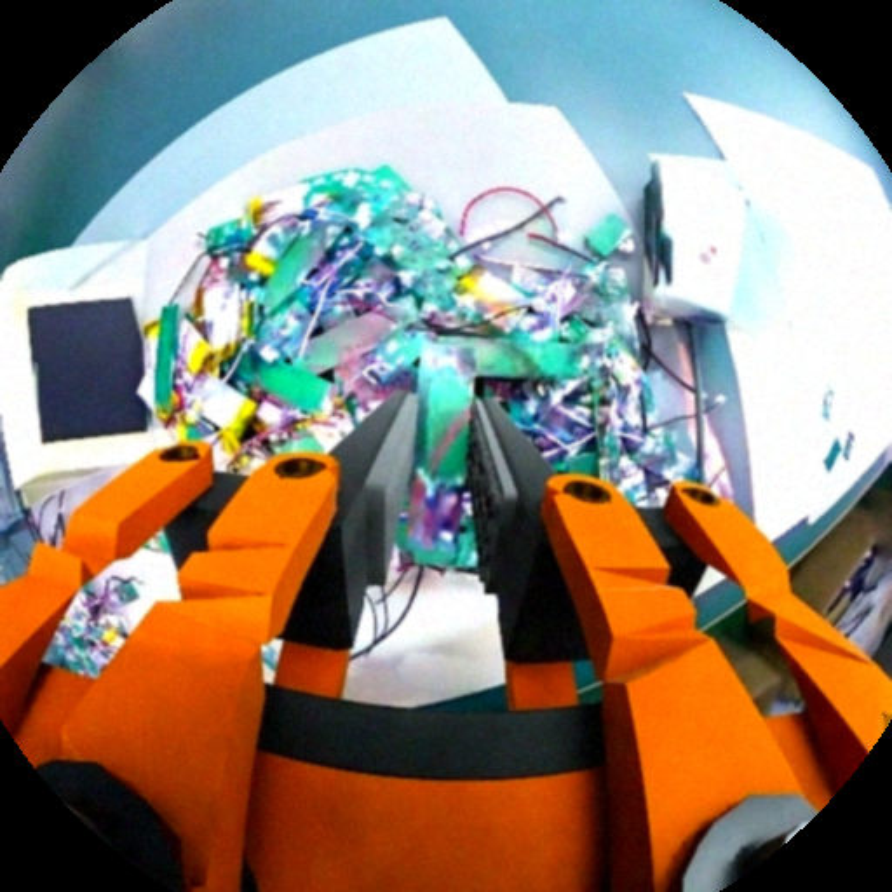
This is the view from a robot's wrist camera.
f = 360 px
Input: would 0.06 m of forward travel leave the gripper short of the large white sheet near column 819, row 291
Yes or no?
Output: Yes.
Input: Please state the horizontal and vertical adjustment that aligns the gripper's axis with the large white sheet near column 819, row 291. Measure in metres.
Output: Right by 0.345 m, up by 0.105 m.
